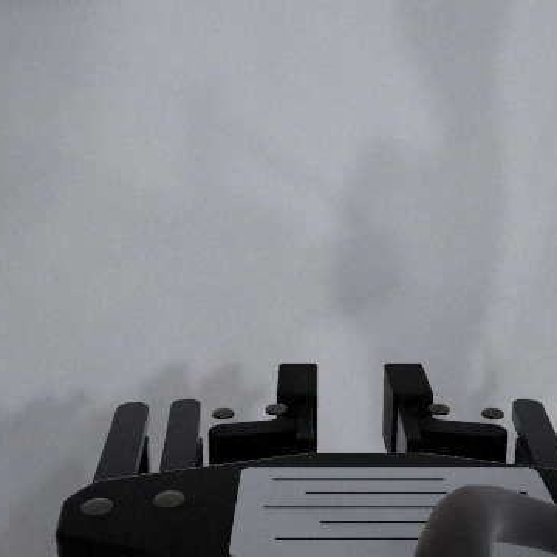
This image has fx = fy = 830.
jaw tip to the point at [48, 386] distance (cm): 7.4
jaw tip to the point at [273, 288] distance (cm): 7.3
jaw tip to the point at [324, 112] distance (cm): 10.4
